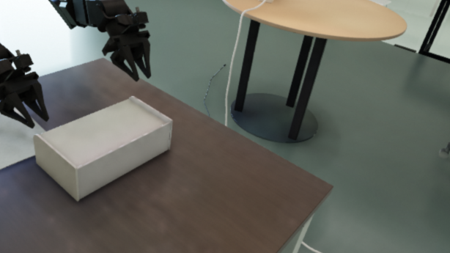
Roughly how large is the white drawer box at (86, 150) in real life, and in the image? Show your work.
Physical size ≈ 26.1 cm
Edges: (47, 173), (157, 110)
Size in pixels = √((157 - 47)² + (173 - 110)²) = 127 px
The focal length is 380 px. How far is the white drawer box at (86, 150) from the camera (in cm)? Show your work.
Distance = focal length × physical size / size in pixels = 380 × 26.1 / 127 = 78.1 cm
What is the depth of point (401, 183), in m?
2.07
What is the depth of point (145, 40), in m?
0.88
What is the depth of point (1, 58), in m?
0.82
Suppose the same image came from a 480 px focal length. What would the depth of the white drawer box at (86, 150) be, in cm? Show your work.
Distance = focal length × physical size / size in pixels = 480 × 26.1 / 127 = 98.6 cm
